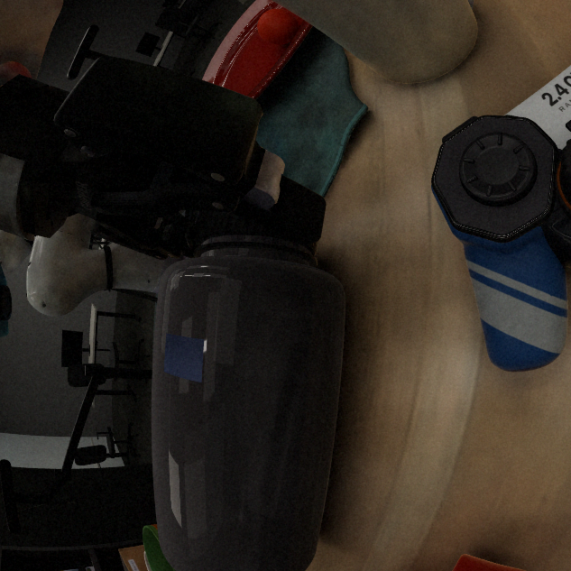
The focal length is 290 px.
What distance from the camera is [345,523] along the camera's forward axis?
0.420 ft

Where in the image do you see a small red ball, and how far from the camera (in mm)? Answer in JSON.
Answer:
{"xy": [269, 29], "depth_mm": 199}

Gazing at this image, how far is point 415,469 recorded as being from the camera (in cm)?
11.0

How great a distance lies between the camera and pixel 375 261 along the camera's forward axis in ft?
0.481

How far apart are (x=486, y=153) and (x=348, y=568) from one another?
220mm

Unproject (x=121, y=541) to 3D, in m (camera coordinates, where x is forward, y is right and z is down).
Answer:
(0.711, -0.632, 1.031)

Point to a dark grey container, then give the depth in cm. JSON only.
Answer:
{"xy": [213, 329], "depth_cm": 10.1}

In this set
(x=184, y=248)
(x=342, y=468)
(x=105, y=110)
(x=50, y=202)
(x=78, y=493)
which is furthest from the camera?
(x=78, y=493)

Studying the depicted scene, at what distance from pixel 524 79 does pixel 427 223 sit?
0.314ft

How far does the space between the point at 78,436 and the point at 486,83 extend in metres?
0.959

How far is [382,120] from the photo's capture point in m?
0.150

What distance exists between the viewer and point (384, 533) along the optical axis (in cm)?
11.0

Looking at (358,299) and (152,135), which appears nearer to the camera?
(152,135)

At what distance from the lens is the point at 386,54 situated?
110 millimetres

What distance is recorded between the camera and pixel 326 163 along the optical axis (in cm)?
17.8

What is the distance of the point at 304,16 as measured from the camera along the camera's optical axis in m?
0.100

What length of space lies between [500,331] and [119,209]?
143 mm

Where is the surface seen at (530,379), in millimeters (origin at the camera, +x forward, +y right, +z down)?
(82, 95, 37)

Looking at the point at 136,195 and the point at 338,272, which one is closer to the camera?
the point at 136,195
